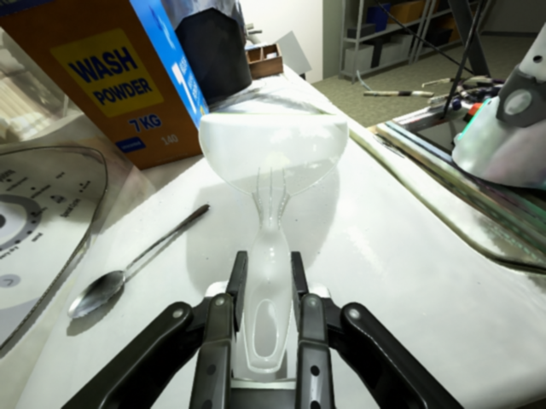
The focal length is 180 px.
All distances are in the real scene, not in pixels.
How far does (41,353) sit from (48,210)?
0.555 ft

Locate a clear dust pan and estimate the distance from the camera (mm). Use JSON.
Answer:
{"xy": [308, 154], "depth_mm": 160}

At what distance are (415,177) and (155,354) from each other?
1.173 feet

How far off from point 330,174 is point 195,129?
268mm

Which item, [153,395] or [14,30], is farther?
[14,30]

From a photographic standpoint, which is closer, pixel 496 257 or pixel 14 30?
pixel 496 257

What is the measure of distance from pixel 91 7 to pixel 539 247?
2.217 ft

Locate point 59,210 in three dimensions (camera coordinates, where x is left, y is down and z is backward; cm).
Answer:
(30.0, 0.9, -25.6)

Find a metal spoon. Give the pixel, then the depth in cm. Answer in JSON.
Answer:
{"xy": [105, 293], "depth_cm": 21.4}

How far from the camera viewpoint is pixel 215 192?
0.985 ft

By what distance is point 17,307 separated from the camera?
7.15 inches

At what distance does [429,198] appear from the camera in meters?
0.233

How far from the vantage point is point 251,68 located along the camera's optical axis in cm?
66.1

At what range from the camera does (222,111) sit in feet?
1.792

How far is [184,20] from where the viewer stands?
0.444 meters

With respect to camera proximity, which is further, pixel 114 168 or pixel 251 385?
pixel 114 168

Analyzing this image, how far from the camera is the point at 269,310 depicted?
170 mm

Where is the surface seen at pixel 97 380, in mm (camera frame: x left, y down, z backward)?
(60, 61, -63)

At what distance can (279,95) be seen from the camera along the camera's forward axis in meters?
0.535
